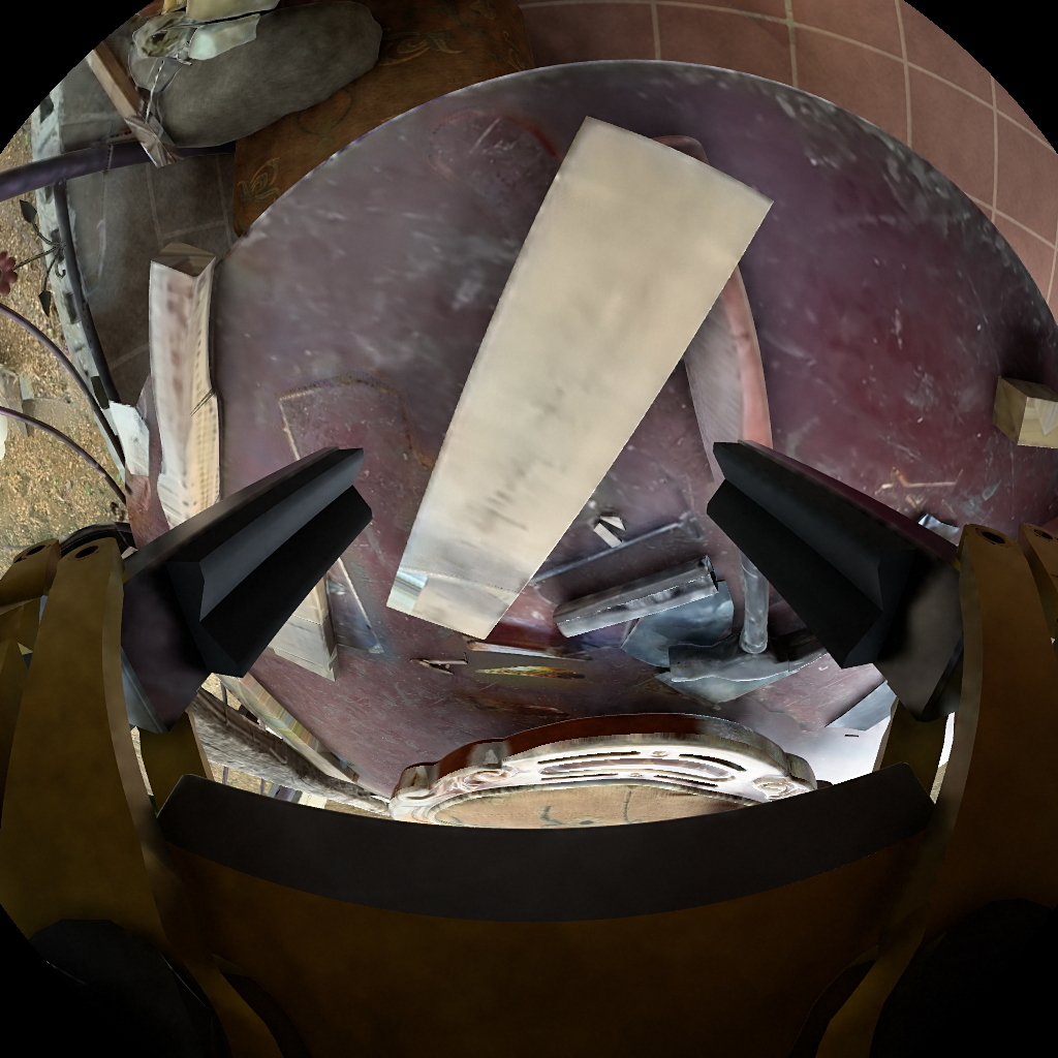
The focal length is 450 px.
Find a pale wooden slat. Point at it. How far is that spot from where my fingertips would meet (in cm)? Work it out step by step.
Where the fingertips would meet: at (538, 461), depth ≈ 13.0 cm
Pale wooden slat: at (503, 456), depth ≈ 19.2 cm
Ahead = object depth − fingertip depth = 19.2 − 13.0 = 6.2 cm
Right of the fingertips ≈ -1.4 cm
Down from the fingertips ≈ -1.2 cm
Total distance = √(ahead² + right² + down²) = √(6.2² + (-1.4)² + (-1.2)²) = 6.5 cm
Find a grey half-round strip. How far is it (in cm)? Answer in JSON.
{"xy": [684, 585], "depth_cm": 25.6}
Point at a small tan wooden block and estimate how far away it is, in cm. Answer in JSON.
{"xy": [1015, 411], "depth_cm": 13.4}
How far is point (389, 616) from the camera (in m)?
0.38
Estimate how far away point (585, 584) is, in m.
0.30
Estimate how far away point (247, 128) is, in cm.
41.2
